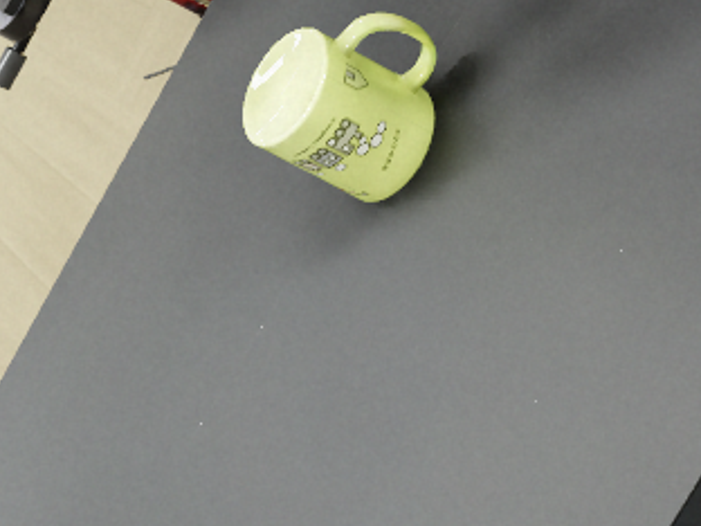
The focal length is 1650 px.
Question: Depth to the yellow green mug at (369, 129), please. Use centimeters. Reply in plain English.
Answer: The range from the camera to the yellow green mug at (369, 129) is 105.0 cm.

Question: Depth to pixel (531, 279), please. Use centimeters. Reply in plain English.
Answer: The range from the camera to pixel (531, 279) is 96.5 cm.

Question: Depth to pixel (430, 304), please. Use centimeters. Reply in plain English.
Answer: The range from the camera to pixel (430, 304) is 102.4 cm.

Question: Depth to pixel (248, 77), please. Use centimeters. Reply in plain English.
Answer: The range from the camera to pixel (248, 77) is 128.3 cm.

